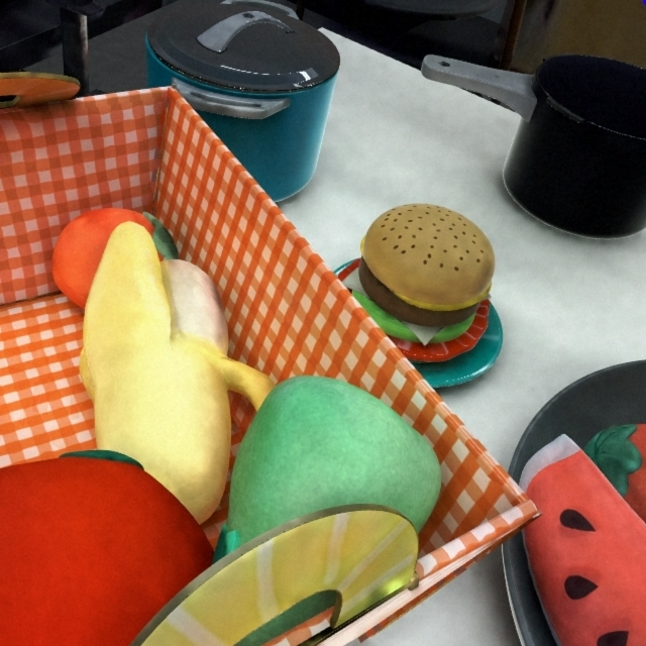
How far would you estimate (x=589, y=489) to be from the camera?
0.269 metres

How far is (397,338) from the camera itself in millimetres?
370

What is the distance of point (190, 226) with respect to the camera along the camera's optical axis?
34.8cm

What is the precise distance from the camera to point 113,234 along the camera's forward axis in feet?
0.996

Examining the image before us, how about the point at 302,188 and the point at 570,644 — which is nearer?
the point at 570,644

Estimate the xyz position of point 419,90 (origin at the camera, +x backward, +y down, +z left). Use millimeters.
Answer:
(-617, -193, -80)

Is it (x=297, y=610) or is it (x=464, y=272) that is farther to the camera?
(x=464, y=272)

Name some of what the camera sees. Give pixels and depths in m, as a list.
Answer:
- cookware [216,56]: 0.408 m
- black pot [586,113]: 0.542 m
- yellow plush banana [160,405]: 0.267 m

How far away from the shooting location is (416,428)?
24.1 centimetres

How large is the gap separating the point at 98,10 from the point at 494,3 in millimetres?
1432

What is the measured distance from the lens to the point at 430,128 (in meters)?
0.573

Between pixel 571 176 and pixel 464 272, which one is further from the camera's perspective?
pixel 571 176

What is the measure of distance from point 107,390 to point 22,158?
0.405ft

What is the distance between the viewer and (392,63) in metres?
0.647

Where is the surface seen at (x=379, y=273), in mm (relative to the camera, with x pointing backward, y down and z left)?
(-355, -24, -27)

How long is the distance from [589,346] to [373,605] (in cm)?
28.1

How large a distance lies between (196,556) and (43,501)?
0.045m

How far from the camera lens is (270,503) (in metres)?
0.202
